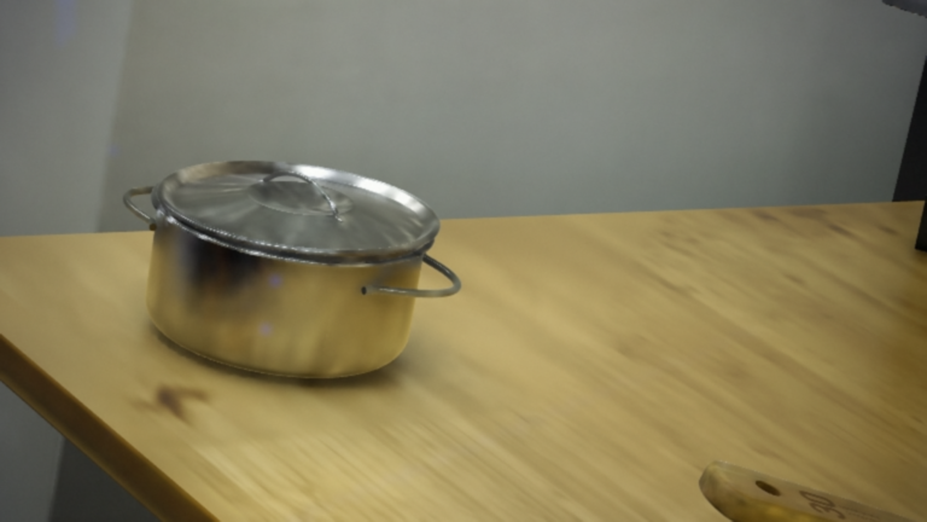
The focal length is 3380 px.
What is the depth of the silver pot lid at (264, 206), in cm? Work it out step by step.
Actual span ≈ 12.0 cm
Edge pixels: (156, 193), (440, 229)
Apparent span = √((440 − 156)² + (229 − 193)²) = 286 px
Distance from the camera = focal length × actual span / apparent span = 3380 × 12.0 / 286 = 141.8 cm
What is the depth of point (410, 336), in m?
1.48
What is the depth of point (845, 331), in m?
1.58
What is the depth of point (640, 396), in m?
1.45
